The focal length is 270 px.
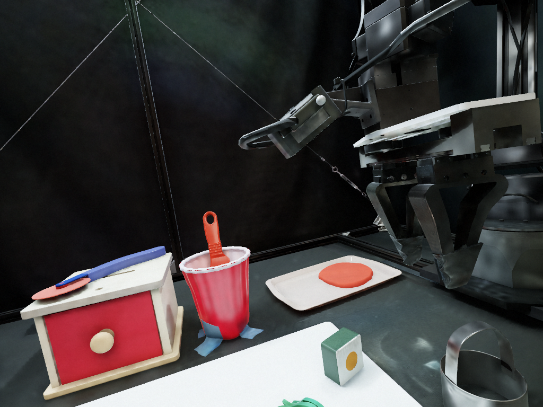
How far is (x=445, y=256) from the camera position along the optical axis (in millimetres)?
180

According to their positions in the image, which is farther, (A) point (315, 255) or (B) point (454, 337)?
(A) point (315, 255)

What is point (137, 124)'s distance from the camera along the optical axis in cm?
61.9

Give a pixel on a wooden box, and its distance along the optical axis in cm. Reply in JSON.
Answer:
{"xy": [110, 339], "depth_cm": 31.0}

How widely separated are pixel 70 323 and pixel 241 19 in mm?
717

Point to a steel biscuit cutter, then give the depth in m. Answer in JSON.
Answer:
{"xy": [475, 363], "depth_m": 0.240}

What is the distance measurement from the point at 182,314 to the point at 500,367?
1.359ft

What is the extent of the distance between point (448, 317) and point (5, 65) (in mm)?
892

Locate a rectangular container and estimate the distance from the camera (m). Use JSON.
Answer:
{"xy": [300, 286], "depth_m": 0.501}

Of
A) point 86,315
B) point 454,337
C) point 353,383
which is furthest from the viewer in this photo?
point 86,315

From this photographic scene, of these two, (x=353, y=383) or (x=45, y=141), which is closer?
(x=353, y=383)

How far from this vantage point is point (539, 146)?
341 millimetres

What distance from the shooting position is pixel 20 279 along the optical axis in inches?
22.39

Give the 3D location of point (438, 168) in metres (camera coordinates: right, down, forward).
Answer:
(0.102, -0.021, 0.166)

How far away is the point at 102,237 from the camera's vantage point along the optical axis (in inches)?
24.03

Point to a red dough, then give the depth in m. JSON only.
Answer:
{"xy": [345, 277], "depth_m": 0.492}

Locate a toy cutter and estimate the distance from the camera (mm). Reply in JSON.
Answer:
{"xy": [110, 268], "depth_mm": 389}

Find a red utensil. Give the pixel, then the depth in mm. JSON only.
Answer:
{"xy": [212, 231], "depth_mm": 444}

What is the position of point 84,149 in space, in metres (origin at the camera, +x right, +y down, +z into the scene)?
(-0.409, -0.117, 0.590)

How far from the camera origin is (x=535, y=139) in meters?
0.136

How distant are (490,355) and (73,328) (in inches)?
16.84

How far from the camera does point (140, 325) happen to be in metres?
0.336

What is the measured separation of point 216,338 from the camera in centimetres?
37.1
